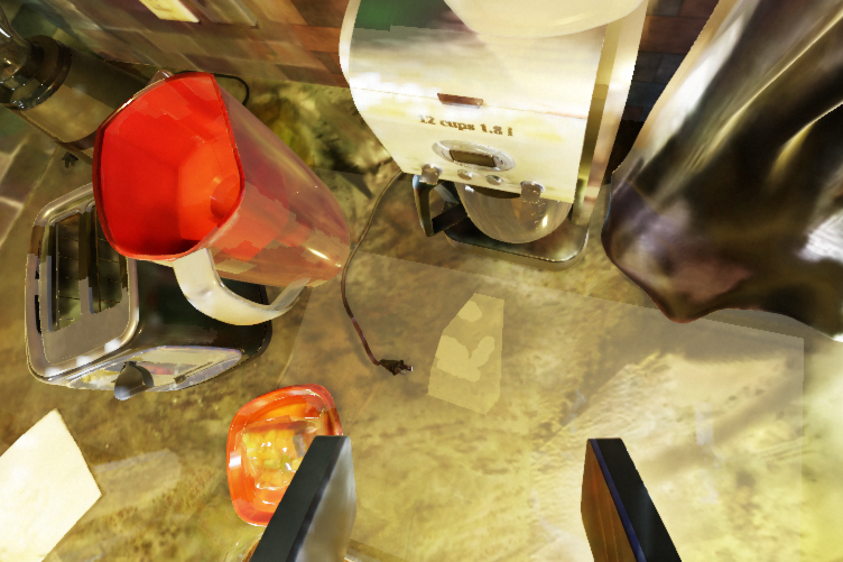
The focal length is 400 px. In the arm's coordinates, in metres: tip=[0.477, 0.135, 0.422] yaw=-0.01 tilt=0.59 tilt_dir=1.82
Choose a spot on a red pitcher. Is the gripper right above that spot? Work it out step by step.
Red pitcher: pixel (274, 224)
Going straight down, the gripper lands at: (533, 380)
Offset right in the picture ≈ -0.251 m
Offset up in the picture ≈ 0.155 m
Picture right, in the arm's axes = (cos(yaw), sin(yaw)) = (cos(-0.01), sin(-0.01)) = (1.000, -0.010)
Picture up, in the arm's axes = (-sin(yaw), cos(yaw)) = (0.010, 1.000)
Move = offset right × picture right + offset up × picture up = -0.251 × (1.000, -0.010) + 0.155 × (0.010, 1.000) = (-0.249, 0.158) m
New position = tip + move = (0.477, 0.135) + (-0.249, 0.158) = (0.228, 0.293) m
Length of the move = √((-0.249)² + 0.158²) = 0.295 m
Lined up (within 0.02 m)? 0.295 ≥ 0.02, so no
